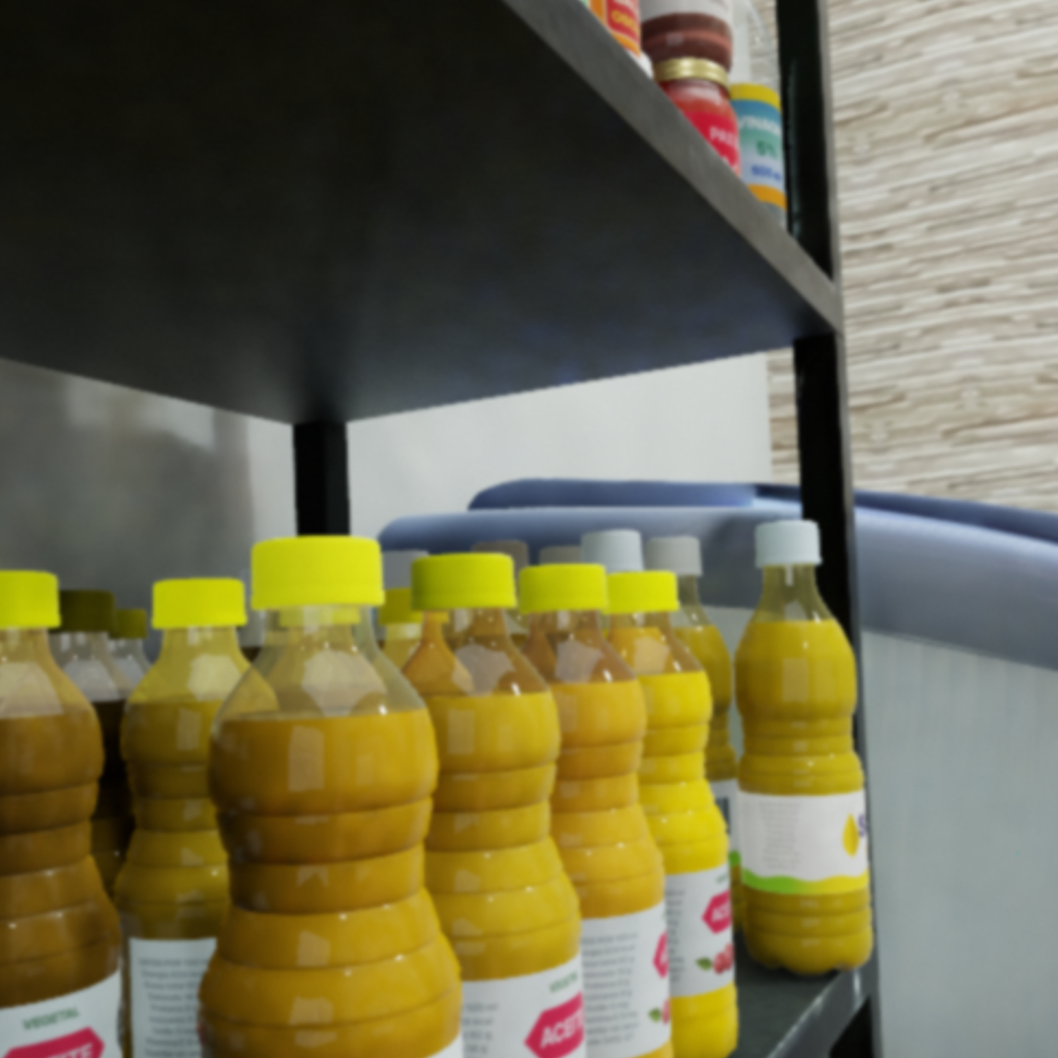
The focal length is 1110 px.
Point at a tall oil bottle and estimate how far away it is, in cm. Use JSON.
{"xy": [807, 702], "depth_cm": 54.5}
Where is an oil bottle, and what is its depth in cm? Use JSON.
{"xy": [29, 932], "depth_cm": 30.1}
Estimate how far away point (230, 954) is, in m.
0.249
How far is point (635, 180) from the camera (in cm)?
40.9
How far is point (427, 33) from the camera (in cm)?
30.6
